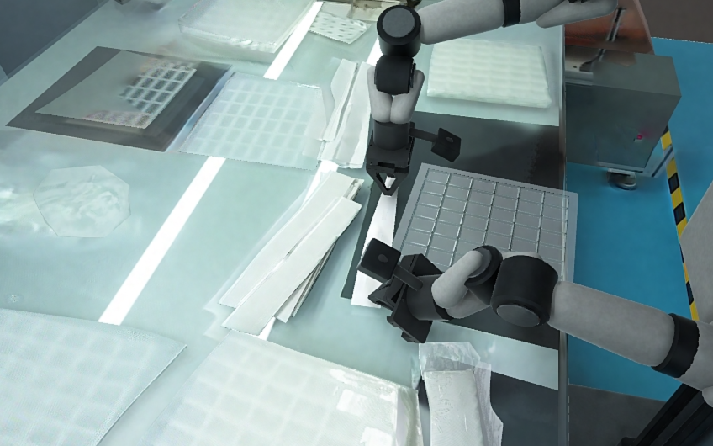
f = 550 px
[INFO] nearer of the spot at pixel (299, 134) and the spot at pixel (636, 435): The spot at pixel (299, 134).
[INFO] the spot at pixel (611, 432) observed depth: 124.5 centimeters.
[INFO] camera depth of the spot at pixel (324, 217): 89.9 centimeters.
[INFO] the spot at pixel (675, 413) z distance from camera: 95.9 centimeters.
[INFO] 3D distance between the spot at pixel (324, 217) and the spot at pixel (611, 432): 86.1 centimeters.
